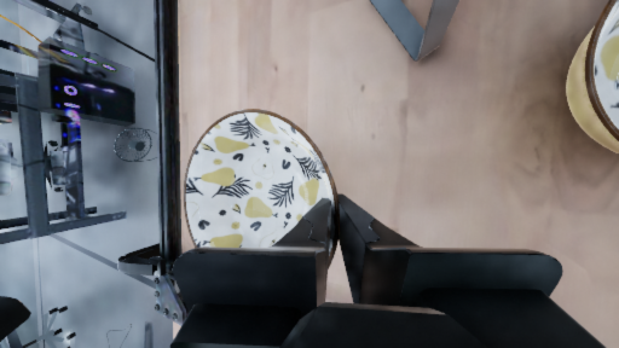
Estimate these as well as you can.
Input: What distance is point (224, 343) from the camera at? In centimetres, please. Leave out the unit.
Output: 3.4
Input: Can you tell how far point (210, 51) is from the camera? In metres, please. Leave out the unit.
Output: 0.247
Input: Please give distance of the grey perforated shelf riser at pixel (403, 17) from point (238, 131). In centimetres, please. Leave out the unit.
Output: 16.5
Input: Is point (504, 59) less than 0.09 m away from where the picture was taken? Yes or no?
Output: No.
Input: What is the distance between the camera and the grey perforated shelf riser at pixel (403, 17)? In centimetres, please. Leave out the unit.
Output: 15.8
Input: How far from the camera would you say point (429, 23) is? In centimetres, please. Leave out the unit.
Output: 11.1
